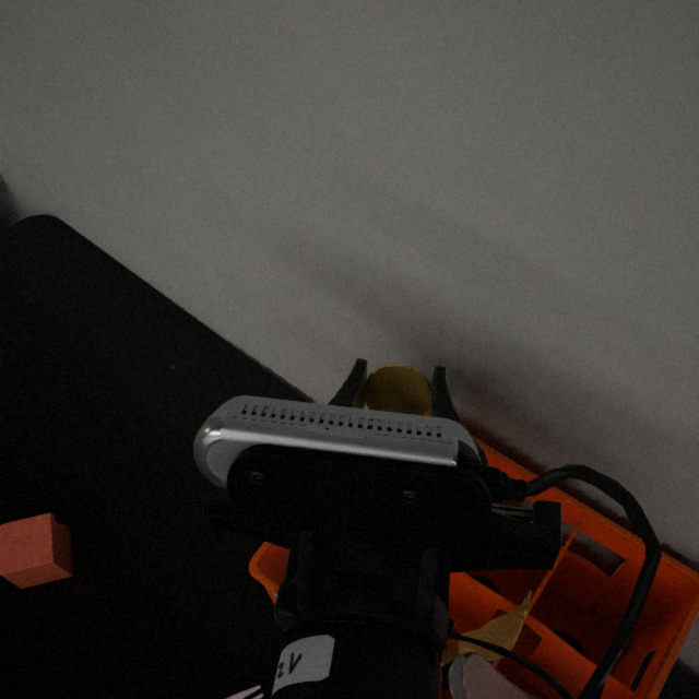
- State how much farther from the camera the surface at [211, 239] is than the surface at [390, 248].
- 13.3 centimetres
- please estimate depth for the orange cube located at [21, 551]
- 49.8 centimetres
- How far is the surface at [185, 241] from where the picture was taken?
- 53.2 centimetres
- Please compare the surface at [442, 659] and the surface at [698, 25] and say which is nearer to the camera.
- The surface at [698, 25]
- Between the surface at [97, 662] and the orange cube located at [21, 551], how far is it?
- 8.9 centimetres
